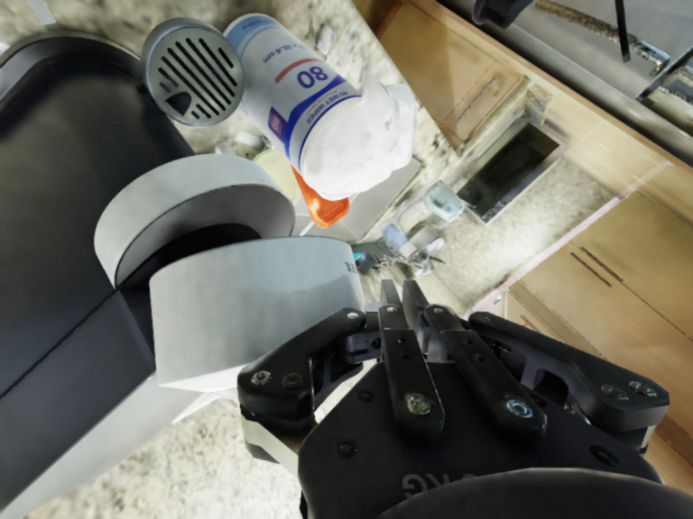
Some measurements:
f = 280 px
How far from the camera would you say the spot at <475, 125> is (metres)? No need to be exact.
Depth: 1.21 m.

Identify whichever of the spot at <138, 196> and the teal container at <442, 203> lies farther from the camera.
The teal container at <442, 203> is further away.

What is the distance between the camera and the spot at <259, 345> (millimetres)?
The spot at <259, 345> sits about 130 mm away.

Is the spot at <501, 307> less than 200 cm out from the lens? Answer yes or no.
yes

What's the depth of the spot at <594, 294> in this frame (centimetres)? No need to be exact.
I'd estimate 129 cm.

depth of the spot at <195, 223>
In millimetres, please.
Roughly 176 mm from the viewpoint.

